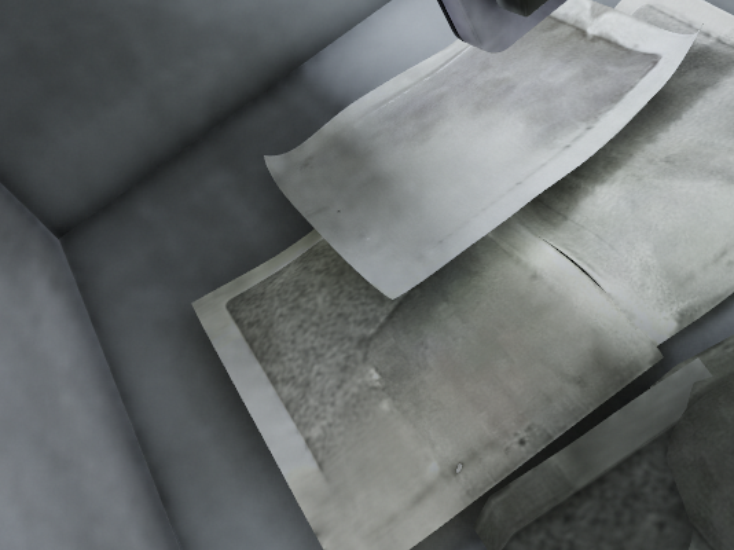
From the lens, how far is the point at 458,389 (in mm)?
143

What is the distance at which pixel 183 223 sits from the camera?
21.6cm

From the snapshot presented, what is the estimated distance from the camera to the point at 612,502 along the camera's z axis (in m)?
0.118

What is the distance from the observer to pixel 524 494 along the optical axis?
0.122 metres

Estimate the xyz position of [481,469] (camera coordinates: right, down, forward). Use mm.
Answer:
(18, 31, 135)

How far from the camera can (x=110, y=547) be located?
0.427 feet

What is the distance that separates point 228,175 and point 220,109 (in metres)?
0.026

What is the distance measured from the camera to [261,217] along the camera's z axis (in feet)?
0.672

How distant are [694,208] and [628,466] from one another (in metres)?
0.047

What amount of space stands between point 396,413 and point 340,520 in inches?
0.79

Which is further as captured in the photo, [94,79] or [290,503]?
[94,79]

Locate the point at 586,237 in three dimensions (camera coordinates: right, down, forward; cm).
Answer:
(3.9, -0.7, 14.9)

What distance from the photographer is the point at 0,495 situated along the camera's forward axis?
0.110 m

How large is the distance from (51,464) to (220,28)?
13.3 centimetres

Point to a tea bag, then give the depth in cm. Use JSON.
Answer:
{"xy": [492, 127], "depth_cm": 16.8}

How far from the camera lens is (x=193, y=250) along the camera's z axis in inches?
8.17

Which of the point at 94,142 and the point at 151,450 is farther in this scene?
the point at 94,142

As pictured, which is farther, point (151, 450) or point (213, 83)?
point (213, 83)
